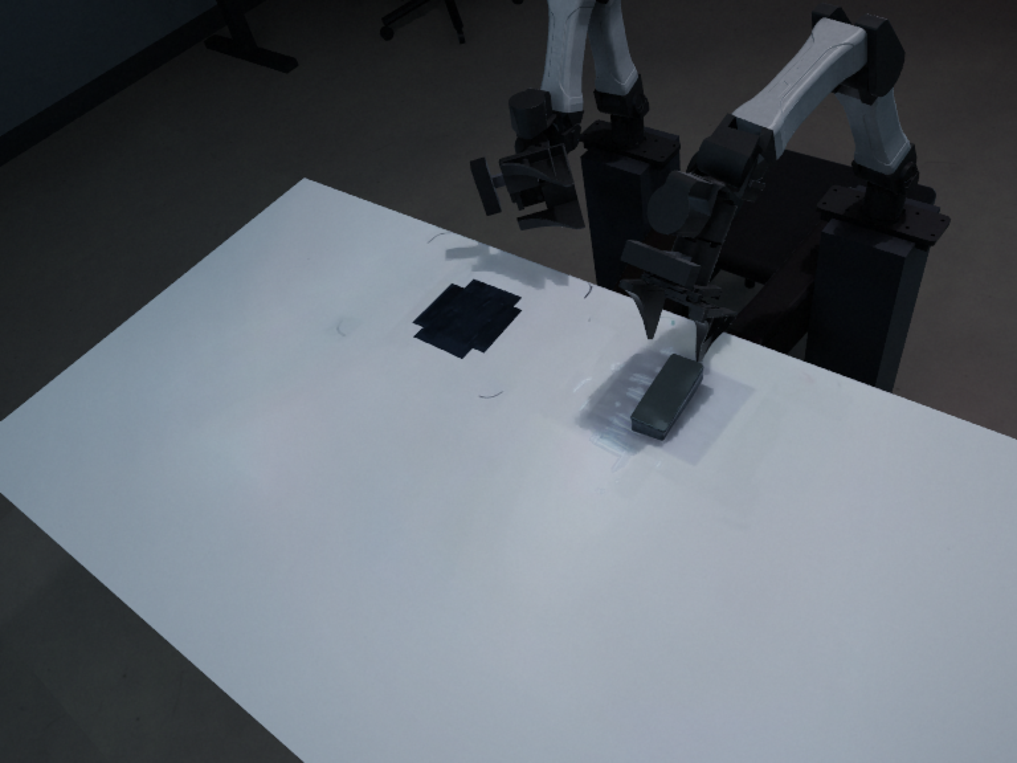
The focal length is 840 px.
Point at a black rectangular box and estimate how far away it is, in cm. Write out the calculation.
Position in the image: (658, 398)
Edge pixels: (650, 386), (684, 408)
Apparent size = √((684 - 650)² + (408 - 386)²) = 40 px
Actual size ≈ 5.5 cm
Distance from the camera = focal length × actual size / apparent size = 840 × 5.5 / 40 = 115.5 cm
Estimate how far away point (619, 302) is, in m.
1.297
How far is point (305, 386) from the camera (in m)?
1.298
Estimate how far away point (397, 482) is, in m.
1.146
